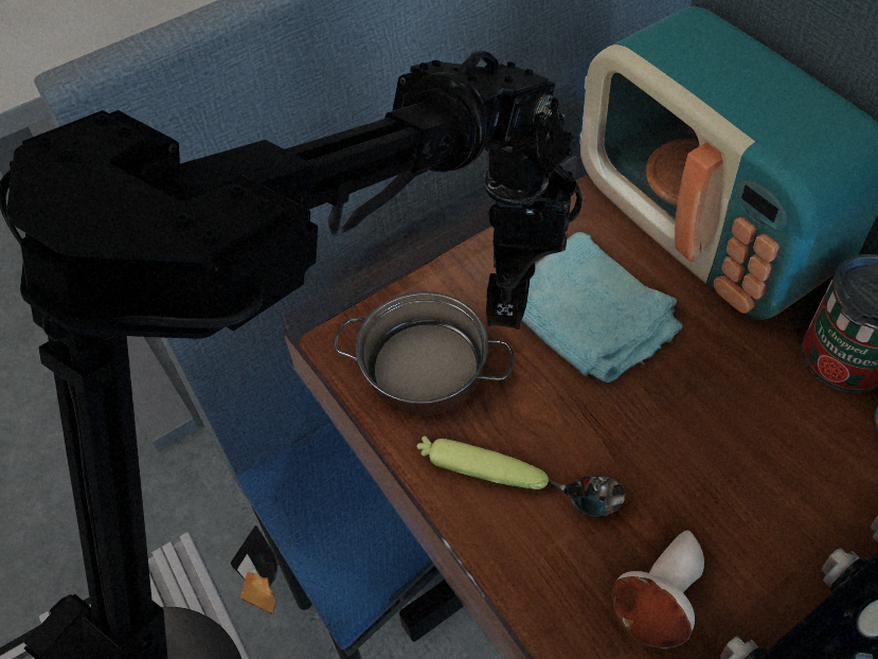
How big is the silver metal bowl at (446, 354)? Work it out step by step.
Physical size ≈ 9.8 cm
Edges: (377, 394), (470, 307)
Size in the image = √((470 − 377)² + (394 − 307)²) = 127 px
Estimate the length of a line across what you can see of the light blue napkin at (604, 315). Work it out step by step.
Physical size ≈ 12.2 cm
Edges: (538, 261), (652, 355)
Size in the image = √((652 − 538)² + (355 − 261)²) = 148 px
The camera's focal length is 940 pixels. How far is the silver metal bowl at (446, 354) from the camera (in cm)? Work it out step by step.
Depth = focal length × physical size / size in the image = 940 × 9.8 / 127 = 72.5 cm
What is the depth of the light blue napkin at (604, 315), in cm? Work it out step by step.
Depth = focal length × physical size / size in the image = 940 × 12.2 / 148 = 77.5 cm
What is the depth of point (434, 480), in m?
0.671
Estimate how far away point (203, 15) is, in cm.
67.1
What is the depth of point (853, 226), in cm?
68.7
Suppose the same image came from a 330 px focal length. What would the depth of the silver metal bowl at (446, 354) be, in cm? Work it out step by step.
Depth = focal length × physical size / size in the image = 330 × 9.8 / 127 = 25.5 cm
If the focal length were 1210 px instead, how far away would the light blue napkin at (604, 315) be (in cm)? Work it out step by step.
Depth = focal length × physical size / size in the image = 1210 × 12.2 / 148 = 99.7 cm
